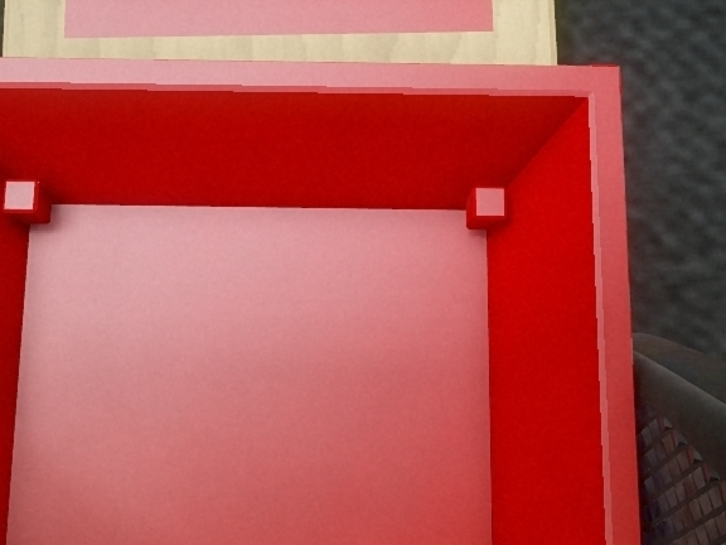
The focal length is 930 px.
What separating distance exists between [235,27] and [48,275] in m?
0.048

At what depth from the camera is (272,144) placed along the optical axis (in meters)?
0.078

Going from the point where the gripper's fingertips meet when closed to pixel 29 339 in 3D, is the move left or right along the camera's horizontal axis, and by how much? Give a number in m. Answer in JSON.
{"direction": "left", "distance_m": 0.020}

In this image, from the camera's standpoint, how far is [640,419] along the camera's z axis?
0.231ft

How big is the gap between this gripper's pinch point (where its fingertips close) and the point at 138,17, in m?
0.056

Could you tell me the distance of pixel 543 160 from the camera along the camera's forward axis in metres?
0.078

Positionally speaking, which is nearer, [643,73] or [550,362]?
[550,362]

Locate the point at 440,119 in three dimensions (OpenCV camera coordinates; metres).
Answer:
(0.006, -0.012, 0.076)

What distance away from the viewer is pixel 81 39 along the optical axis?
0.380 ft

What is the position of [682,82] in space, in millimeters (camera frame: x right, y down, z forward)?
(43, -25, 126)

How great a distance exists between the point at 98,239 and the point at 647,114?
0.251ft

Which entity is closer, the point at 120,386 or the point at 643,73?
the point at 120,386

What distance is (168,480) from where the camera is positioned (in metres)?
0.080

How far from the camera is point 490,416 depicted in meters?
0.082

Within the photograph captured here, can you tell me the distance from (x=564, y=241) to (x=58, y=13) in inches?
2.95

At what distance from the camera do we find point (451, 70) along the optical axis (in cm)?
7.4

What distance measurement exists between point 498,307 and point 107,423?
0.036 m

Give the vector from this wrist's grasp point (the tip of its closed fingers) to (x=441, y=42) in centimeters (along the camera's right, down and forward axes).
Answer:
(1.9, -4.1, 2.9)

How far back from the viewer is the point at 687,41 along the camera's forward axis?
0.415ft

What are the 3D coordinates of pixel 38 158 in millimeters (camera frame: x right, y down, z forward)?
(-28, -10, 79)

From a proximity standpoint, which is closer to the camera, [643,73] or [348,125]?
[348,125]

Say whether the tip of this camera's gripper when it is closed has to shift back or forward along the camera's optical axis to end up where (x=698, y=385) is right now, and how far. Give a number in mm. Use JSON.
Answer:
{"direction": "back", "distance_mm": 23}

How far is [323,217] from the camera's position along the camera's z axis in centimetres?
8.5
